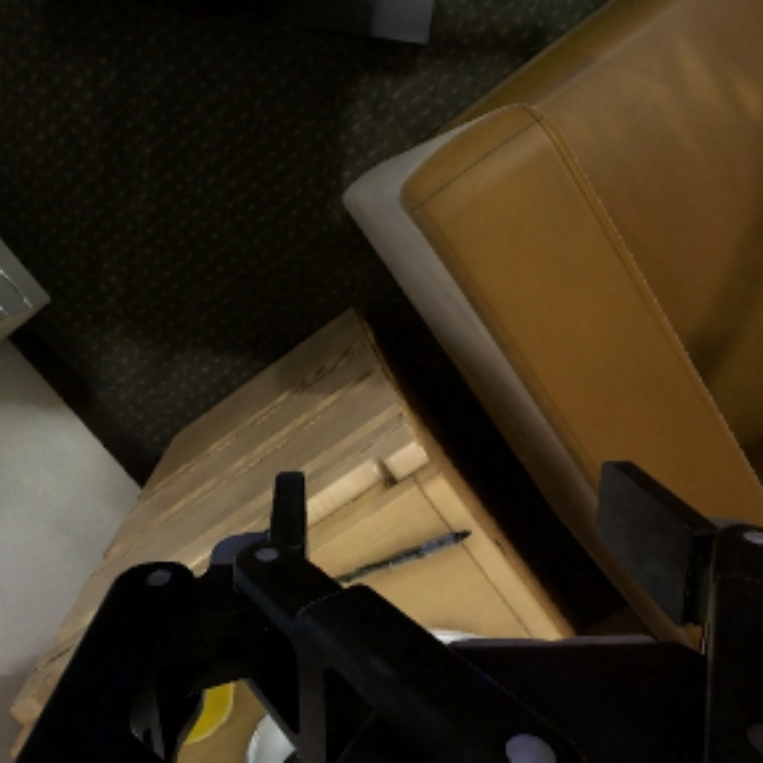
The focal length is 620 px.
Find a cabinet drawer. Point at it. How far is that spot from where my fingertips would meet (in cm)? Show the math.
Where the fingertips would meet: pixel (444, 485), depth ≈ 16.6 cm
Cabinet drawer: pixel (237, 459), depth ≈ 67.6 cm
Forward = object depth - fingertip depth = 67.6 - 16.6 = 51.0 cm
Right of the fingertips ≈ -11.0 cm
Down from the fingertips ≈ 5.8 cm
Total distance = √(forward² + right² + down²) = √(51.0² + (-11.0)² + 5.8²) = 52.5 cm
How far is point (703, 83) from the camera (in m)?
0.586
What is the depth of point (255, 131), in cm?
102.1
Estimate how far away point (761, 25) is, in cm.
57.4
